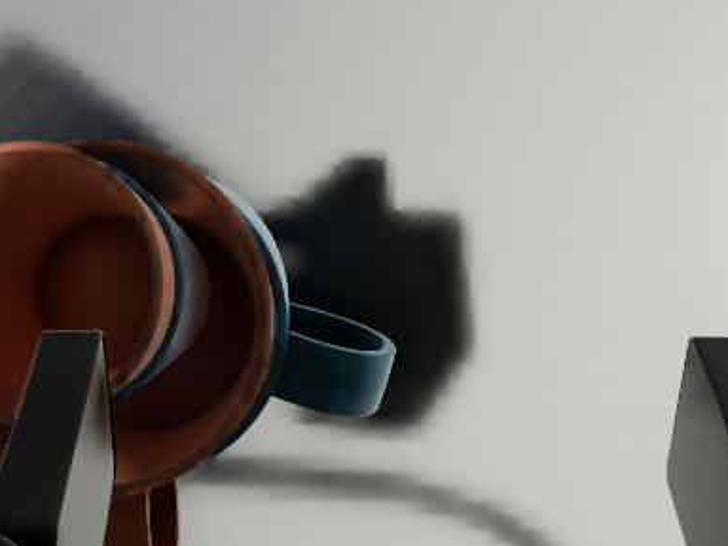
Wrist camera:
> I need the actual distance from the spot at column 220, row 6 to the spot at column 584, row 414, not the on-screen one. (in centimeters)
11.1 centimeters
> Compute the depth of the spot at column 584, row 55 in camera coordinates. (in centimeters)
27.7 centimeters
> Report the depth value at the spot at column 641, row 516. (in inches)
11.5 inches
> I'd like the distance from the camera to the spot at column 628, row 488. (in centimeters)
29.1 centimeters
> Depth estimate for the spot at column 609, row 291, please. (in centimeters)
28.5 centimeters
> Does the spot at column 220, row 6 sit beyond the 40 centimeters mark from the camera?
no
